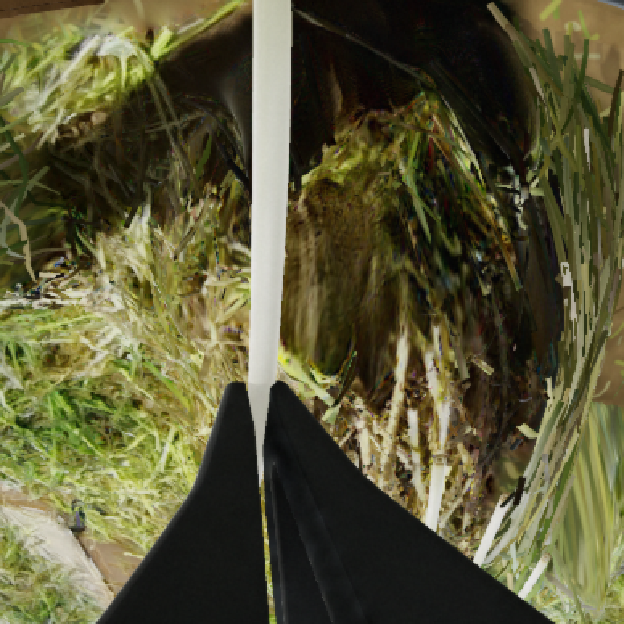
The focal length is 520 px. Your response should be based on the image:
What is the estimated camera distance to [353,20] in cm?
36.9

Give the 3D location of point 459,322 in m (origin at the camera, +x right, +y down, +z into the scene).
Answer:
(0.081, 0.007, 0.277)

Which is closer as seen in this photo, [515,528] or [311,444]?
[311,444]

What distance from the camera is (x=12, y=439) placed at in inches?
25.39

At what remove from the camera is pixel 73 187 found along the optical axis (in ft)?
1.529

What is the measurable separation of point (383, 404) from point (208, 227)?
0.174 meters

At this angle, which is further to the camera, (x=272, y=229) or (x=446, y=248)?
(x=446, y=248)

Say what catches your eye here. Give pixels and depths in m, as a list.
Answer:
- long whitish stalk [264,225]: 0.069 m

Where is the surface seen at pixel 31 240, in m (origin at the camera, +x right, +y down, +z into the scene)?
(-0.263, -0.065, 0.434)

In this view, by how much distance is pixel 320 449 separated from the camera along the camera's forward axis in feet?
0.223

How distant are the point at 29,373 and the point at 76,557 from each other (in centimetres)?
71.2

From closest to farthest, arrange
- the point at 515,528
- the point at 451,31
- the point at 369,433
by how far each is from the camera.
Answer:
the point at 369,433, the point at 515,528, the point at 451,31

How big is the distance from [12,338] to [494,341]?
0.495 meters

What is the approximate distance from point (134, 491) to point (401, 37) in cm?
72.6

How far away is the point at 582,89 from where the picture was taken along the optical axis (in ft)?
1.150

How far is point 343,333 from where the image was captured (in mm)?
281

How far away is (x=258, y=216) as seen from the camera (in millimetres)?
69

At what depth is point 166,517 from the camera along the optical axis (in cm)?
83.7
